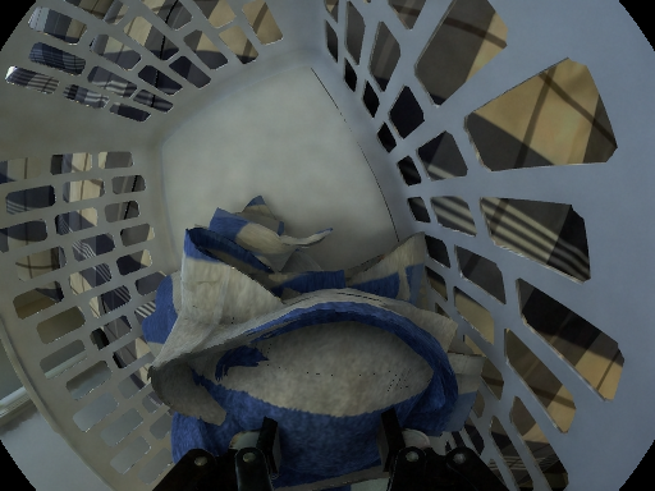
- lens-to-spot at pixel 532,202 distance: 18.9 cm.
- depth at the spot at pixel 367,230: 25.7 cm.
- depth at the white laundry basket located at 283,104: 24.6 cm.
